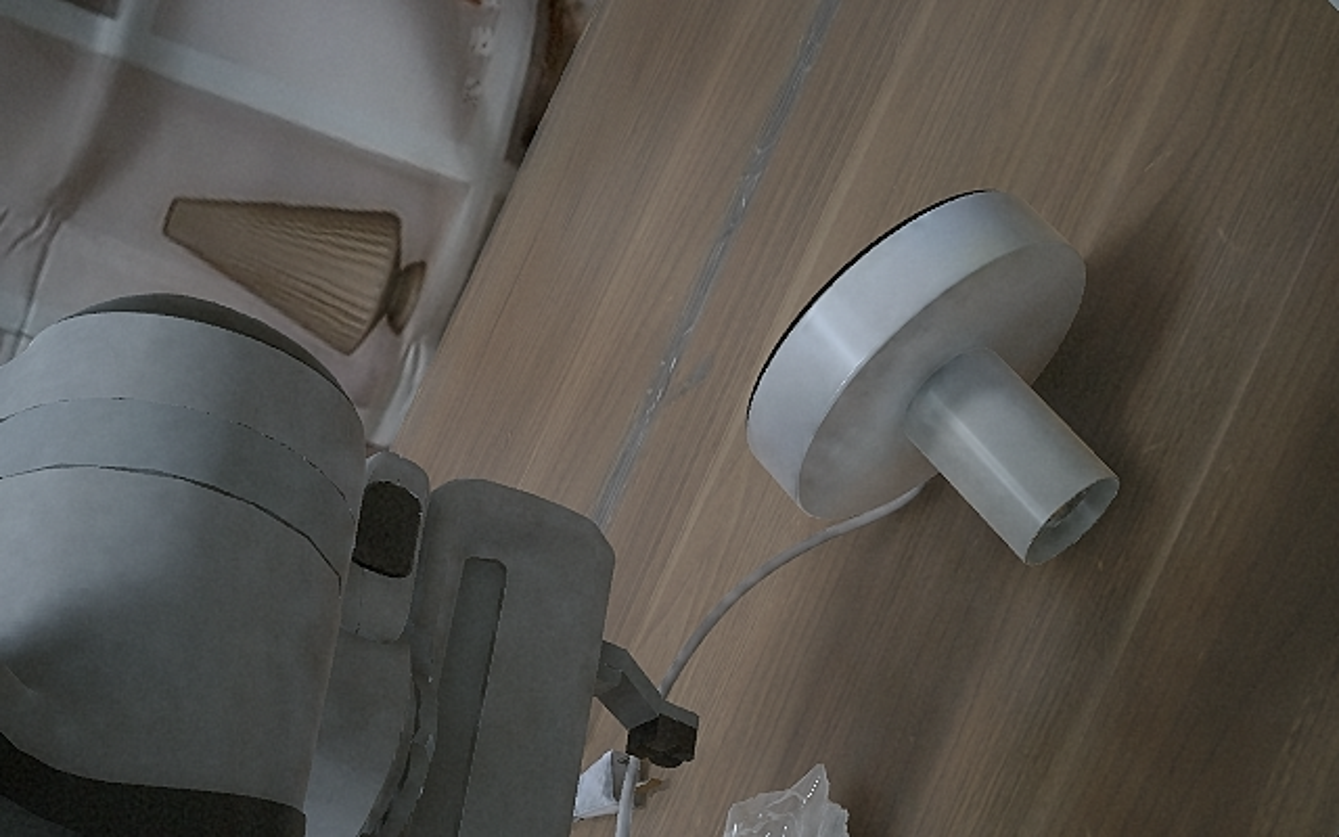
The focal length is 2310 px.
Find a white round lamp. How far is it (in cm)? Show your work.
Pixel: (844, 419)
Endpoints: (845, 518), (1085, 278)
Size in the image = √((1085 − 845)² + (518 − 278)²) = 339 px
Real size ≈ 11.1 cm
Depth = focal length × real size ÷ size in the image = 2310 × 11.1 ÷ 339 = 75.6 cm
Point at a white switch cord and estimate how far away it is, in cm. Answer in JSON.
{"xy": [739, 586], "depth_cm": 81.0}
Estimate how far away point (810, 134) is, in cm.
99.3
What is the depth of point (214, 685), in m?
0.511
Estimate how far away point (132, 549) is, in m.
0.518
